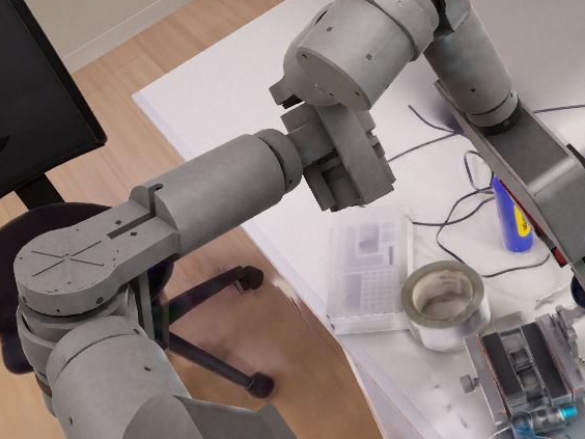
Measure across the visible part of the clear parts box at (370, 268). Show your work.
Real span: about 11.1 cm
Endpoints: (330, 268), (412, 268)
Apparent span = 412 - 330 = 82 px
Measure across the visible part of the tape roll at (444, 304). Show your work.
Real span: about 11.5 cm
Endpoints: (434, 261), (456, 350)
Apparent span = sqrt((456 - 434)^2 + (350 - 261)^2) = 92 px
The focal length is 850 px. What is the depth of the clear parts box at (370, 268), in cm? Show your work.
Depth = focal length * real span / apparent span = 850 * 11.1 / 82 = 115.1 cm
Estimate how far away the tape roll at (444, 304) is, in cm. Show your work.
Depth = focal length * real span / apparent span = 850 * 11.5 / 92 = 106.2 cm
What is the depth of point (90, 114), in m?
2.109
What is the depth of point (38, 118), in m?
2.080
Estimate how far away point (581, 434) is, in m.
0.922
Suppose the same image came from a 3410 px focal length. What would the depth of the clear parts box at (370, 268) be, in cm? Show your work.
Depth = focal length * real span / apparent span = 3410 * 11.1 / 82 = 461.6 cm
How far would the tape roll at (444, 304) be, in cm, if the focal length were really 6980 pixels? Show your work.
Depth = focal length * real span / apparent span = 6980 * 11.5 / 92 = 872.5 cm
